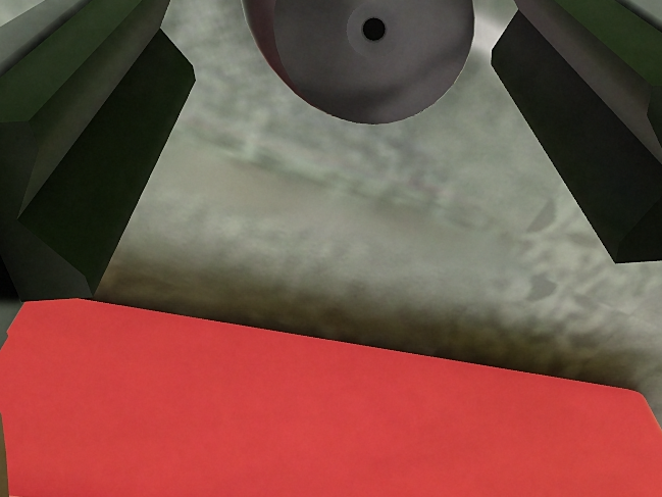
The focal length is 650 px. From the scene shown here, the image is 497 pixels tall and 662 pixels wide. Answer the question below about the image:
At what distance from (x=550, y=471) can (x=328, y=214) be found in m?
0.096

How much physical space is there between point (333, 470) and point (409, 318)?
5.8 cm

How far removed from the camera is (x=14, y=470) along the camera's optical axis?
149 millimetres

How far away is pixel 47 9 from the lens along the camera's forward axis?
0.301ft

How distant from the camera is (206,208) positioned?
0.184 meters

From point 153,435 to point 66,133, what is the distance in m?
0.109

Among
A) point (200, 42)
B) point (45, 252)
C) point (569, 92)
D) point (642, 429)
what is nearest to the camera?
point (45, 252)

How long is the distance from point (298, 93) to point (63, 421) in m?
0.097

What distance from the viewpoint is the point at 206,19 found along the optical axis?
15.6 centimetres

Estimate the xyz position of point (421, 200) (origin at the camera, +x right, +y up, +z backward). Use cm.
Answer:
(2.6, 1.3, -18.2)

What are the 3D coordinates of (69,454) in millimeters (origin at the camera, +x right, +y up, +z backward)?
(-60, -48, -155)

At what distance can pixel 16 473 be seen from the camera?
0.149 meters

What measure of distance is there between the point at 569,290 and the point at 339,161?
0.084 m

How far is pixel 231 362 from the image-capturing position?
0.190 metres

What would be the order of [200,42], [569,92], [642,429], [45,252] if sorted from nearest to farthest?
1. [45,252]
2. [569,92]
3. [200,42]
4. [642,429]

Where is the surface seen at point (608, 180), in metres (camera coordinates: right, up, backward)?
(0.032, 0.008, -0.074)

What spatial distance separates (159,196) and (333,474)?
3.42 inches

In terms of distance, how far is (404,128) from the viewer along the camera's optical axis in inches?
6.70

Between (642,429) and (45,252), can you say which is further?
(642,429)

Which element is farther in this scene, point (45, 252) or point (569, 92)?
point (569, 92)

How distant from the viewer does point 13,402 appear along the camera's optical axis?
16.4 cm

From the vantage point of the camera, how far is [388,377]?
0.199 metres
